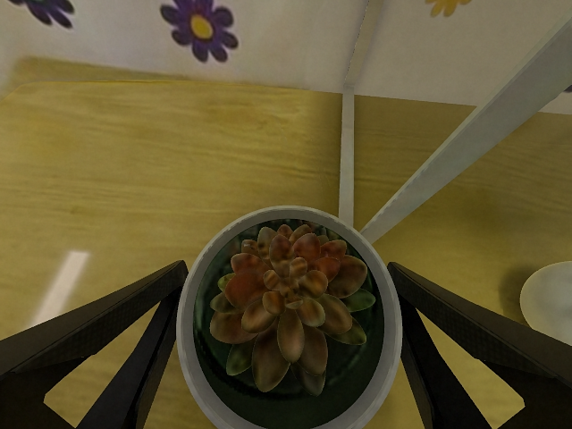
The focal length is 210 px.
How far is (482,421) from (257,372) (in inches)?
2.85

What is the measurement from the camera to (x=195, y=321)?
9.5 cm

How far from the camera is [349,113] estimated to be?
0.724 ft

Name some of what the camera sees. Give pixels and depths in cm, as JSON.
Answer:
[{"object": "red green succulent", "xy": [308, 295], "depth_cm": 7.8}]

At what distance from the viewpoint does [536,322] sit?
0.13 metres

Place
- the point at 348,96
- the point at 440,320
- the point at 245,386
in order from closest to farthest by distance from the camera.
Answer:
the point at 440,320 < the point at 245,386 < the point at 348,96

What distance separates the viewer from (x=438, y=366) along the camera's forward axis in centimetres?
7.4

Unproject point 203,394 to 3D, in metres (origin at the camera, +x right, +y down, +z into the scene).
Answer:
(-0.029, 0.063, 0.072)

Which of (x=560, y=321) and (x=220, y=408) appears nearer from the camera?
(x=220, y=408)

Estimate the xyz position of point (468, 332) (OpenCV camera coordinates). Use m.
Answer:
(0.048, 0.031, 0.054)

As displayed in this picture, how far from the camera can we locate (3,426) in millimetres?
38

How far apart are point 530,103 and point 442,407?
9.0cm

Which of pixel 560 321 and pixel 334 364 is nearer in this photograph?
pixel 334 364

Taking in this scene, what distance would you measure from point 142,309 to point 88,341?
1.8 centimetres

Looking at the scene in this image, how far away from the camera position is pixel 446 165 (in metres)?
0.07

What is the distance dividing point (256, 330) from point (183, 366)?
1.26 inches

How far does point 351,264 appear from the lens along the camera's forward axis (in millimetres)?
88

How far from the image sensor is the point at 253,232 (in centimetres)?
11.4
